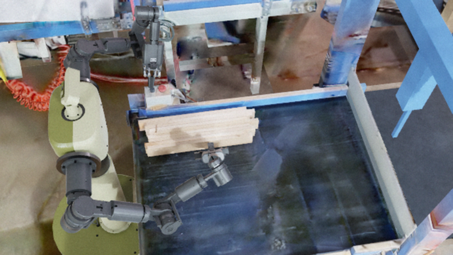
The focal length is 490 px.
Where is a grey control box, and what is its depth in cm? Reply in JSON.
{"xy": [159, 103], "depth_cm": 240.2}
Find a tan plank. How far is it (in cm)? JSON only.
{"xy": [226, 142], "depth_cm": 232.1}
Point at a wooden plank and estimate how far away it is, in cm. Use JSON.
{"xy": [165, 141], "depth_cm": 228.4}
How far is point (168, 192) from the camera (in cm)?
221.2
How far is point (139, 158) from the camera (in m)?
2.309
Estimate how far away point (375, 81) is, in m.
3.790
